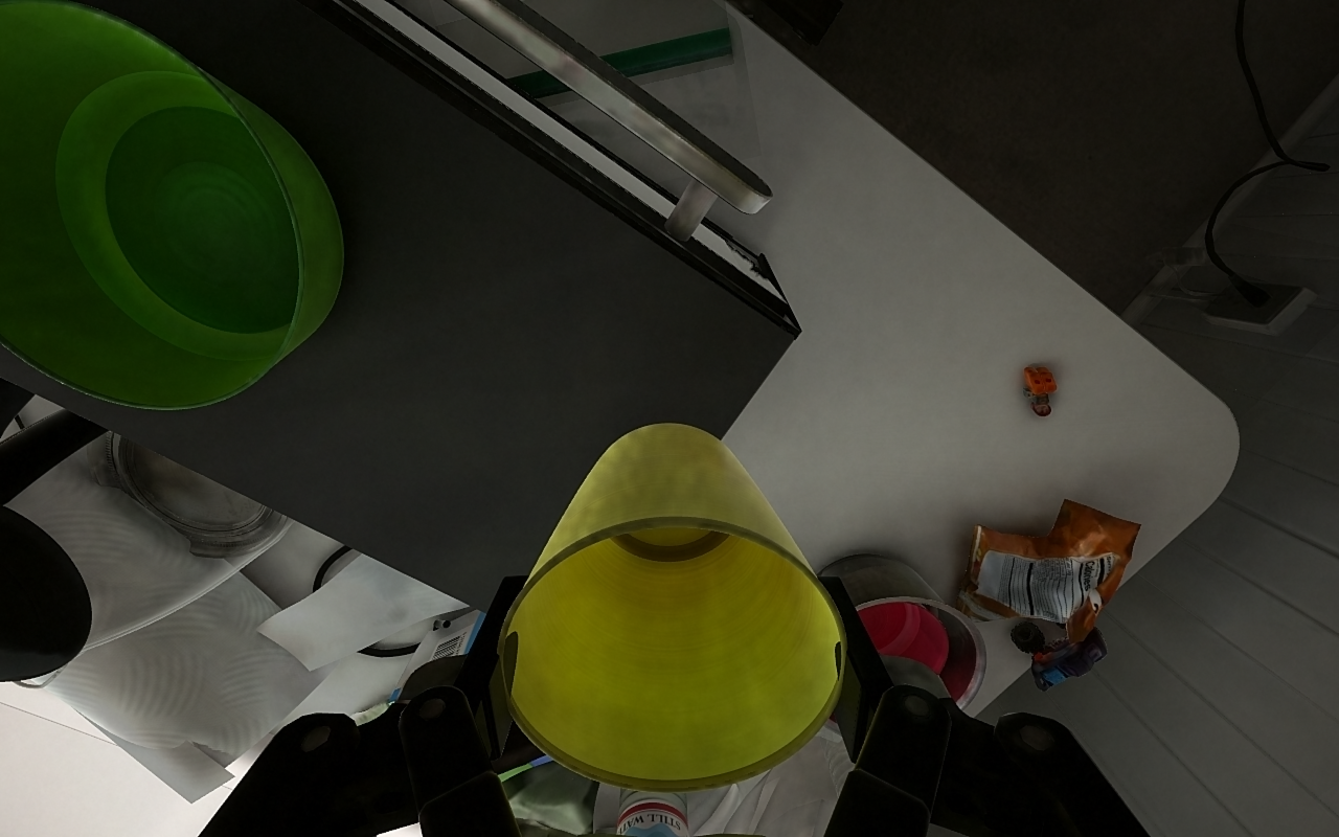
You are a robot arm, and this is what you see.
Can you estimate how wide the yellow cup at (664,572) actually is? Tell me briefly.

Around 7.8 cm, I'd say.

